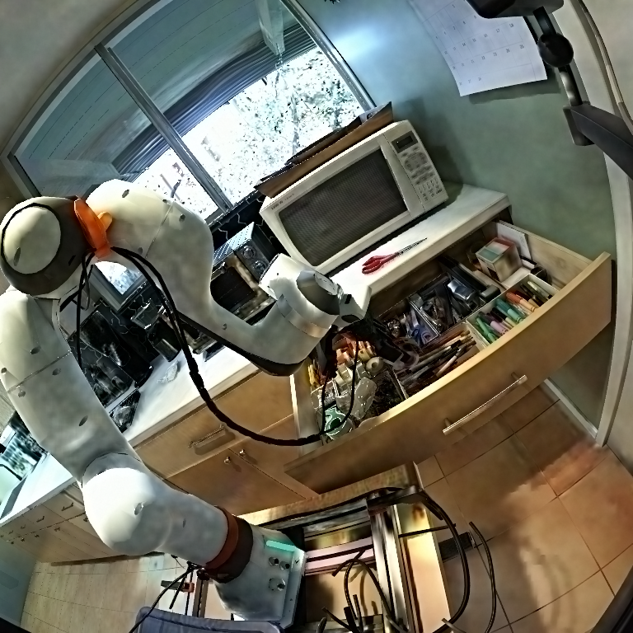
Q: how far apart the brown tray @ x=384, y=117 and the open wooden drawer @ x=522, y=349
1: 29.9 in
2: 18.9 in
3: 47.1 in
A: 1
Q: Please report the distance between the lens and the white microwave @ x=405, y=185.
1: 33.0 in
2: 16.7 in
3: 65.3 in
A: 1
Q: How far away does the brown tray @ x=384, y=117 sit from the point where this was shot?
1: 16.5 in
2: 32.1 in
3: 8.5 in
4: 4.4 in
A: 2
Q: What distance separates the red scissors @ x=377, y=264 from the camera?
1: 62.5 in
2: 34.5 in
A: 2
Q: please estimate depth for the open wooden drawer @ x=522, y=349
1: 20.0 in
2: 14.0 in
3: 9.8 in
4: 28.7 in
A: 1
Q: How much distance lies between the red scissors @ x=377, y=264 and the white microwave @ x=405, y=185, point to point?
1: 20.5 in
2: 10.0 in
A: 2
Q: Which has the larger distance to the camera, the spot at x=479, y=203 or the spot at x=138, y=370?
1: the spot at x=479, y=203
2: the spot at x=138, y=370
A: 2
